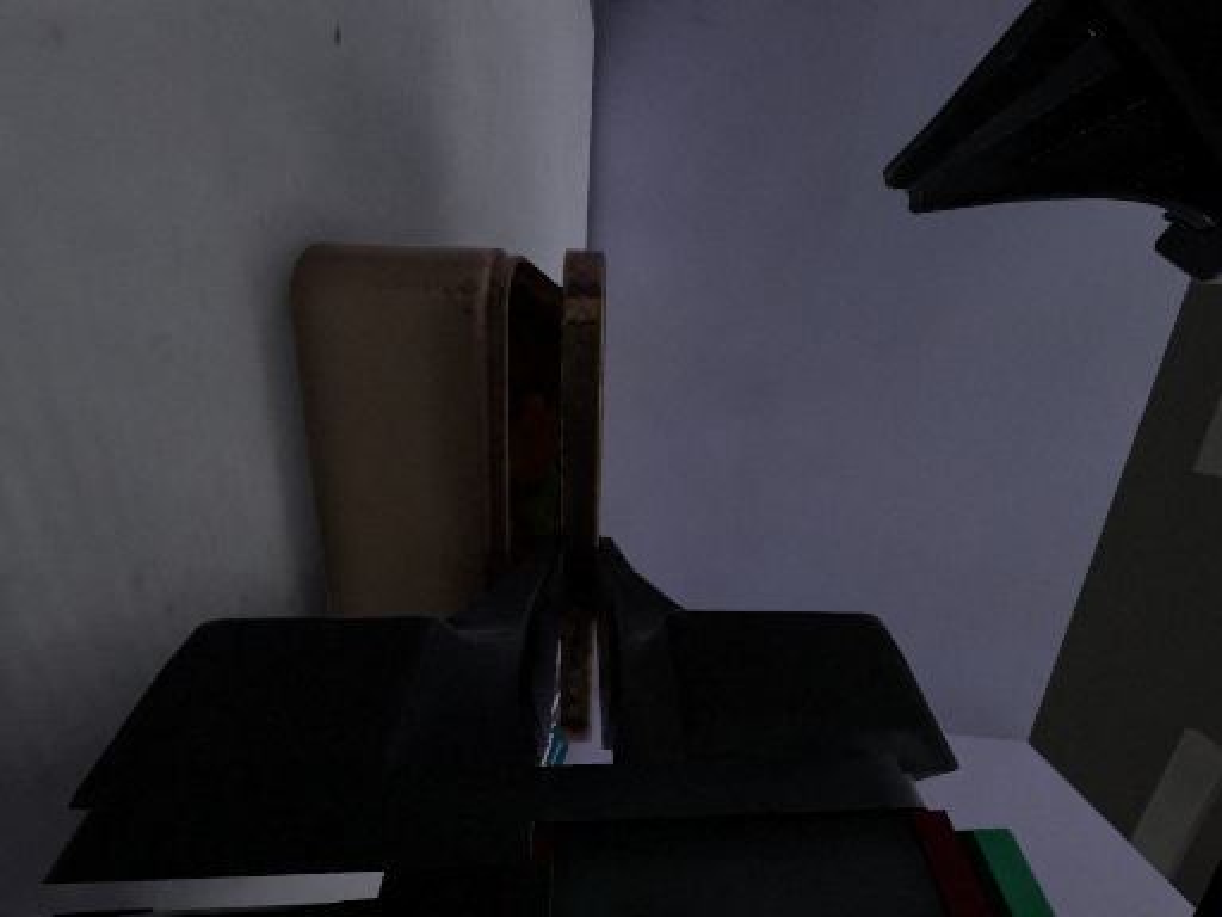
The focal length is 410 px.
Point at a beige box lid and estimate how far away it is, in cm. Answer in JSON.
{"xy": [583, 402], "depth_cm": 12.0}
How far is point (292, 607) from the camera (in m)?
0.12
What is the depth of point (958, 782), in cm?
73.7
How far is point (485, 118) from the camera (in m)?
0.24
